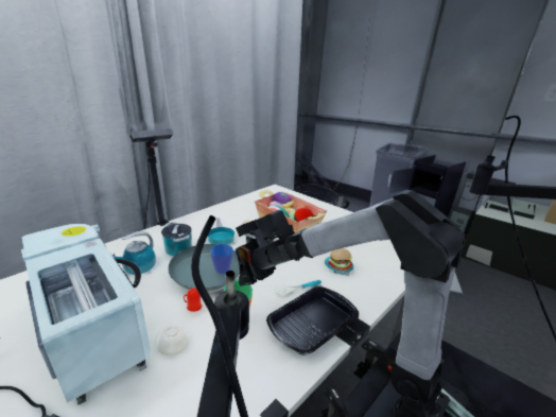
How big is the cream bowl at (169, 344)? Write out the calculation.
True size: about 7.8 cm
Edges: (157, 340), (188, 340)
Size in pixels = 188 - 157 = 31 px
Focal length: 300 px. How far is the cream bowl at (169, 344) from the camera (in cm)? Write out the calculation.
Depth = focal length * true size / size in pixels = 300 * 7.8 / 31 = 75.5 cm
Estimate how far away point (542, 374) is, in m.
1.523
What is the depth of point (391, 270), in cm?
103.5
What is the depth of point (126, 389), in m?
0.658
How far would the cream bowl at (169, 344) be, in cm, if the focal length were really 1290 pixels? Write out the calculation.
Depth = focal length * true size / size in pixels = 1290 * 7.8 / 31 = 324.6 cm
